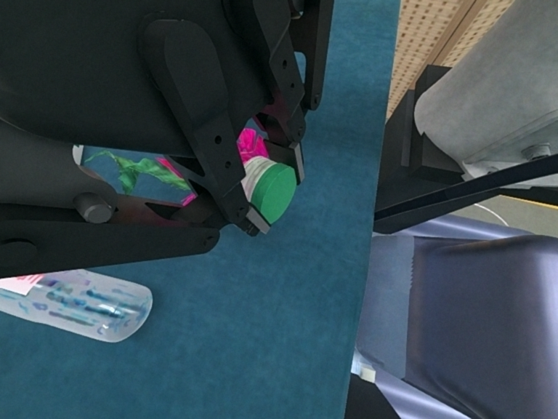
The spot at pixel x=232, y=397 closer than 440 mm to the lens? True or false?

True

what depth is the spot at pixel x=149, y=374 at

193 mm

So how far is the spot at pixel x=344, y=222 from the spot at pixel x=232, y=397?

216 mm

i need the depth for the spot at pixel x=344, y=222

230 mm

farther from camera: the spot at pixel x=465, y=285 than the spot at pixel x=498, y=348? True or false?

True

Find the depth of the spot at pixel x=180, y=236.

63 mm

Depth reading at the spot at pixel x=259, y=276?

217 mm

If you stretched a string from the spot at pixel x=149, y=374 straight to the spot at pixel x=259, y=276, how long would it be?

148 mm

